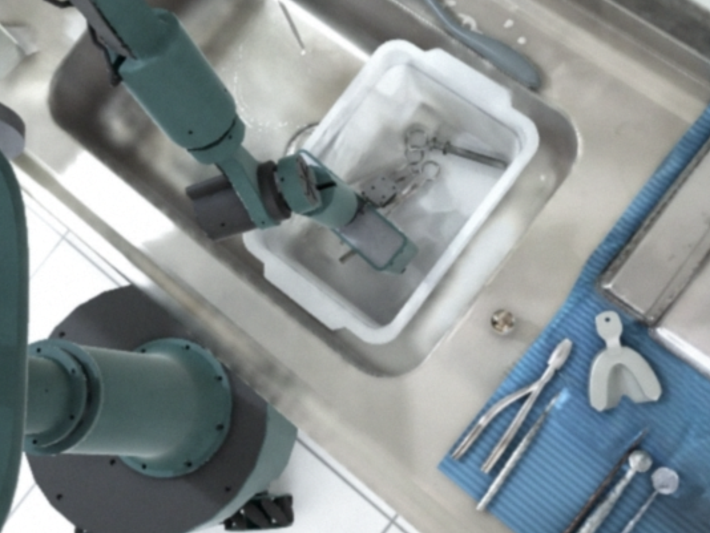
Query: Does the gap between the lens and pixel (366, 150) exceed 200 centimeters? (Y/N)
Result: N.
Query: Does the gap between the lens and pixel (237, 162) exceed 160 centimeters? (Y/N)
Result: N.
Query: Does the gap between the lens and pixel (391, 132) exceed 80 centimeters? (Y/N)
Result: Y.
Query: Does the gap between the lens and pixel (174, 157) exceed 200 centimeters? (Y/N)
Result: N.
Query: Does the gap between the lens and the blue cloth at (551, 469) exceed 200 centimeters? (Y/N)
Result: N.
